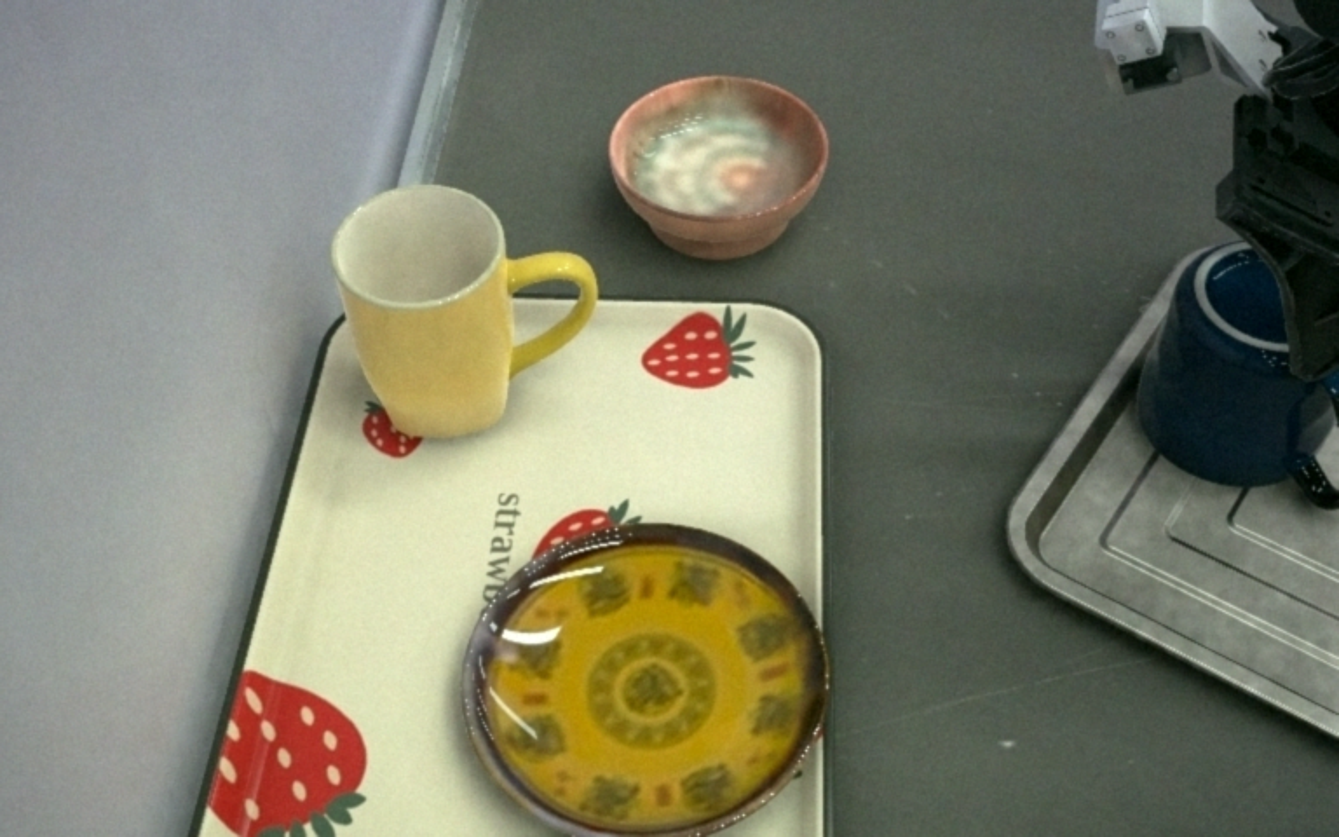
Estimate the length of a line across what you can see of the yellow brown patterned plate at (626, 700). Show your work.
Actual size ≈ 15.6 cm
Opposite edges: (460, 680), (829, 680)
Size in the image = 829 − 460 = 369 px
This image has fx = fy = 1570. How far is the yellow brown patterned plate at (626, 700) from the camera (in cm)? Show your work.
Distance from the camera = focal length × actual size / size in the image = 1570 × 15.6 / 369 = 66.4 cm
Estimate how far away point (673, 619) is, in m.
0.698
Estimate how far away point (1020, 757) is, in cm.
66.3
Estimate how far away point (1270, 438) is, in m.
0.718
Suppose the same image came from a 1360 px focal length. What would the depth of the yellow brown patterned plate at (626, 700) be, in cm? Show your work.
Distance from the camera = focal length × actual size / size in the image = 1360 × 15.6 / 369 = 57.5 cm
